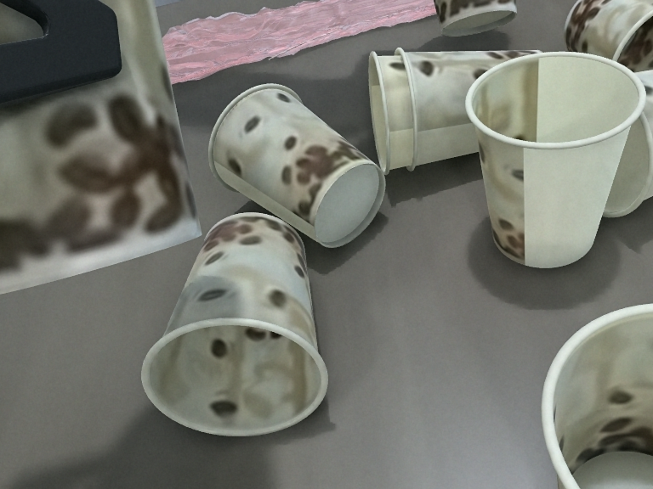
Q: How far from the cream patterned paper cup at column 273, row 126 is pixel column 371, row 474 (cm)?
A: 19.6 cm
Q: From the camera, how far is pixel column 337, row 251 (cm)?
A: 33.2 cm
Q: Pixel column 150, row 483 nearer to the lens than the cream patterned paper cup at column 273, row 126? Yes or no?
A: yes
Q: From where this photo was taken, how far away is pixel column 556, row 70 (cm)?
A: 26.9 cm
